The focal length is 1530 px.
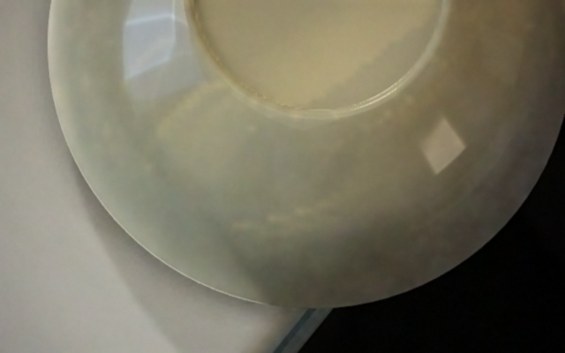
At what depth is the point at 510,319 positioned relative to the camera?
1.370m

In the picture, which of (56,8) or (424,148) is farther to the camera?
(56,8)

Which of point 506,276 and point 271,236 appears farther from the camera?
point 506,276

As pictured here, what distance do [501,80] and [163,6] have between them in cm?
8.1

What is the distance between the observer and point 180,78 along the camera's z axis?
1.158 ft

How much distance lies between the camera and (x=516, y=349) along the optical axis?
1.365 meters

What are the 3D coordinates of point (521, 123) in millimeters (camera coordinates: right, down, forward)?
(57, -13, 368)

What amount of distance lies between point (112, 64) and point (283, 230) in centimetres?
5.6

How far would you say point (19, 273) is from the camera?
16.26 inches

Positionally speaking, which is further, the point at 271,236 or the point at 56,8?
the point at 56,8

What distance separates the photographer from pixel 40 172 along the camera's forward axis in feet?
1.370

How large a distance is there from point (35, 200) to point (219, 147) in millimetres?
83

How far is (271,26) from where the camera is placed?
13.89 inches

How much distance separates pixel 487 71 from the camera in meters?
0.358

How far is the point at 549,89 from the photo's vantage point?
0.376 meters

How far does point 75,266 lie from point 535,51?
13.7 centimetres

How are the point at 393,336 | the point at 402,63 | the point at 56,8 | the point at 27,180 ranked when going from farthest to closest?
the point at 393,336 > the point at 27,180 > the point at 56,8 > the point at 402,63

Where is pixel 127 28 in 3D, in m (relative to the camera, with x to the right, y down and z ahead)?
(-0.036, -0.035, 0.359)

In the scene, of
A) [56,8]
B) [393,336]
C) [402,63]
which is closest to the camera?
[402,63]

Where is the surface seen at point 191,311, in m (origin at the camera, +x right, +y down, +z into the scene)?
(-0.025, 0.037, 0.413)

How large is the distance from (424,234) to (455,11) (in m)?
0.055

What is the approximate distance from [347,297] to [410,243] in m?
0.028

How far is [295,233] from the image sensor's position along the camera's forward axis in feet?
1.182
